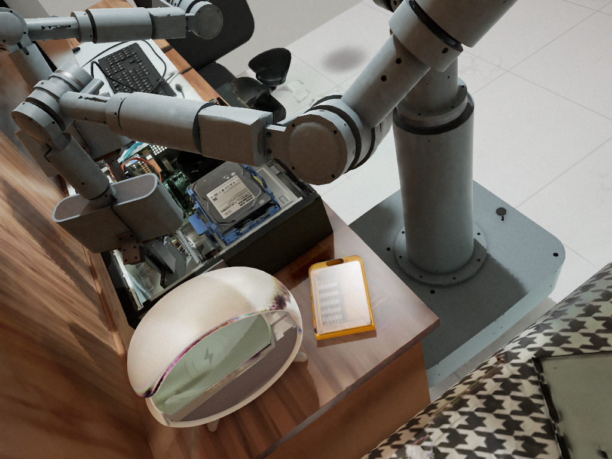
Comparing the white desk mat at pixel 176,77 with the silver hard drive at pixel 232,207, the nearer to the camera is the silver hard drive.
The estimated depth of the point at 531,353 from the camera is 29.1 inches.
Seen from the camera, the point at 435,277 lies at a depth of 48.6 inches.
